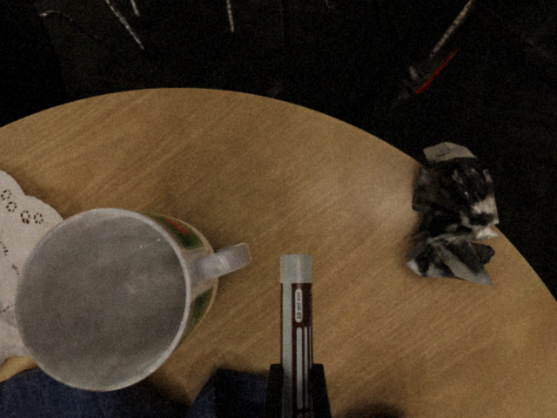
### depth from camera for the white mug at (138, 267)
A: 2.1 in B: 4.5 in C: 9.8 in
C

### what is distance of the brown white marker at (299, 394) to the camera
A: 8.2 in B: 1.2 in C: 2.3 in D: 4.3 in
D

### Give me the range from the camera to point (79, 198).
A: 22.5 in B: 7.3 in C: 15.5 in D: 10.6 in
D

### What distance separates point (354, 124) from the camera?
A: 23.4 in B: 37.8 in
A

